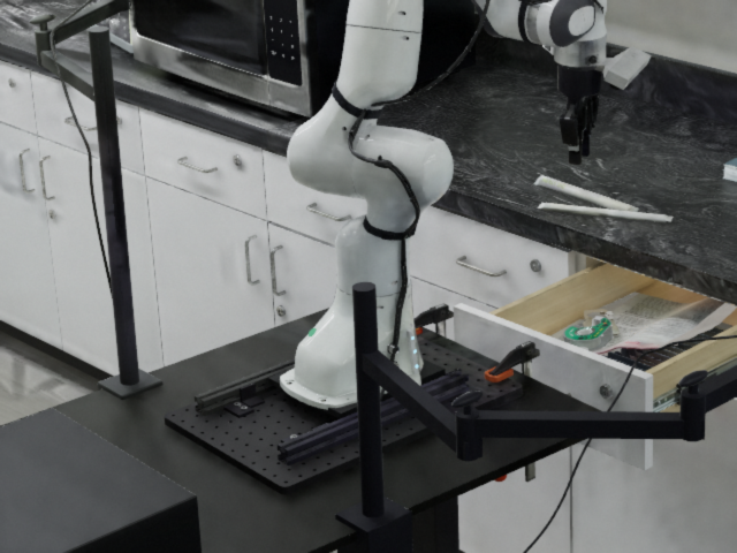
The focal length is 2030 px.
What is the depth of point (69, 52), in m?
4.602
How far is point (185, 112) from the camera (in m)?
4.229
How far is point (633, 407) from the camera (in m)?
3.101
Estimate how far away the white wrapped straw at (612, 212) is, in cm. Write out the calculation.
Actual span ≈ 23.6 cm
Edge pixels: (539, 205), (671, 219)
Span in pixels = √((671 - 539)² + (219 - 205)²) = 133 px
Distance = focal length · actual span / span in pixels = 2030 · 23.6 / 133 = 360.2 cm
